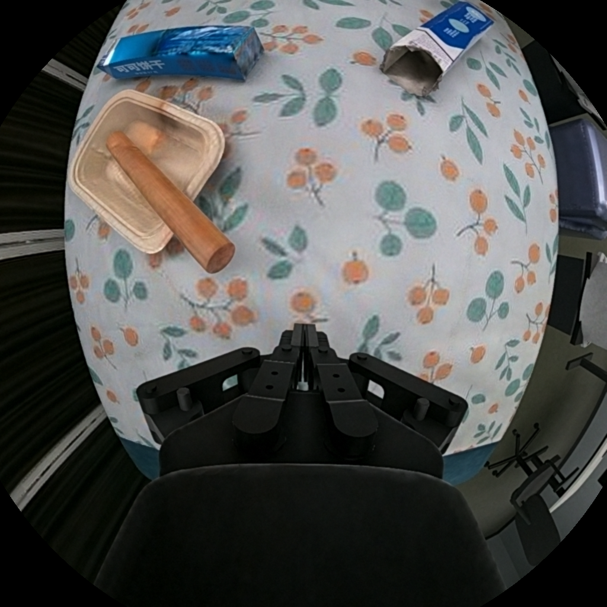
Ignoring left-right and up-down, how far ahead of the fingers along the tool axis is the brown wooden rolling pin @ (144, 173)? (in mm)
26 mm

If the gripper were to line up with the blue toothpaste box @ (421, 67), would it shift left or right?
right

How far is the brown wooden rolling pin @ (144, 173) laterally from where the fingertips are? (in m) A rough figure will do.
left by 0.13 m

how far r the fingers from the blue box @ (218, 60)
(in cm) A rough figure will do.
26 cm

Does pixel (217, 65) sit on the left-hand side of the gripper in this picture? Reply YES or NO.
YES

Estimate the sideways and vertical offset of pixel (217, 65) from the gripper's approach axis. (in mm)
left by 84 mm / up by 249 mm

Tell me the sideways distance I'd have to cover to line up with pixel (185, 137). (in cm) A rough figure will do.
left by 11 cm

